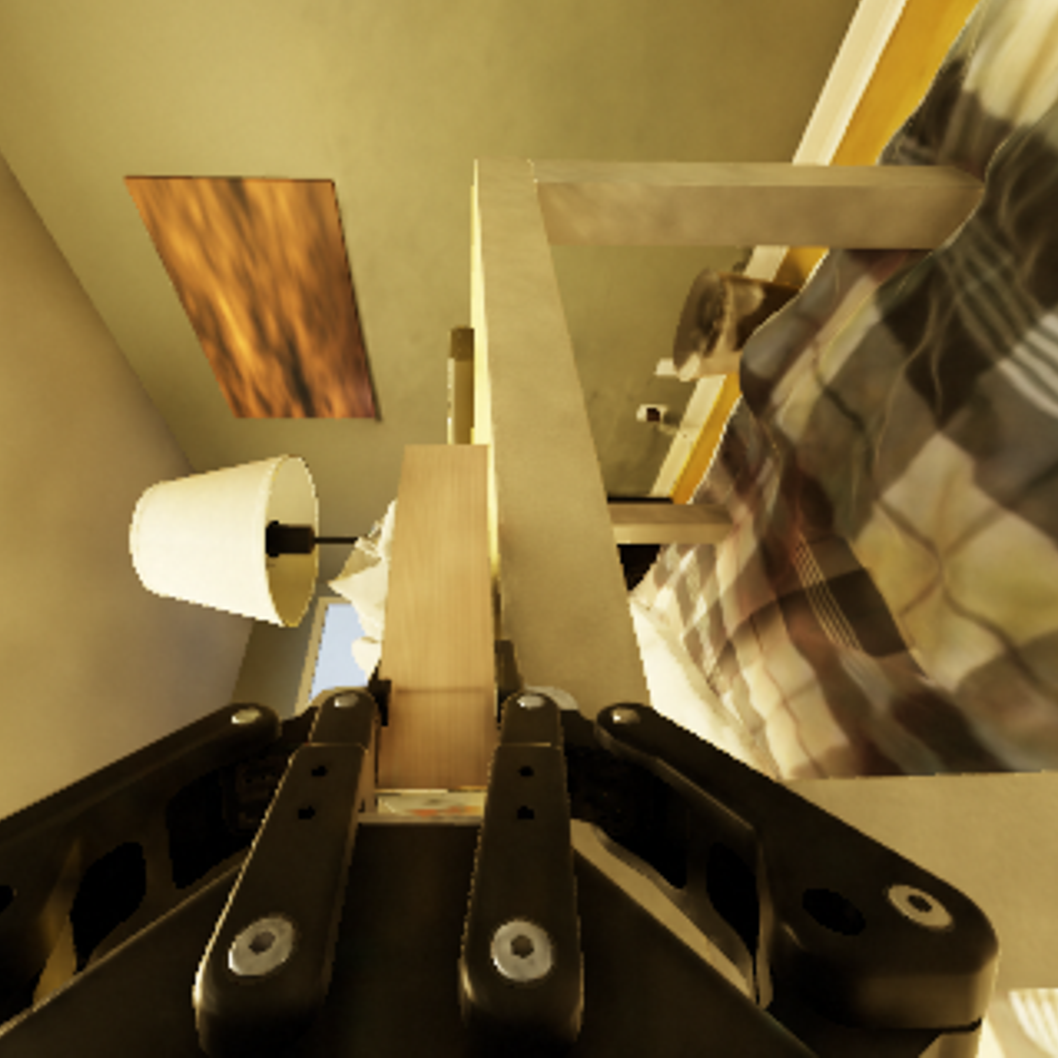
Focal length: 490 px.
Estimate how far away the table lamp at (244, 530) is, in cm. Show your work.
True size: about 18.7 cm
Edges: (225, 609), (262, 461)
Size in the image = sqrt((262 - 225)^2 + (609 - 461)^2) = 153 px
Depth = focal length * true size / size in the image = 490 * 18.7 / 153 = 59.9 cm
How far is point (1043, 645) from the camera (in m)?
0.347
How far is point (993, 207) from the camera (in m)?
0.380
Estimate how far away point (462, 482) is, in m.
0.158
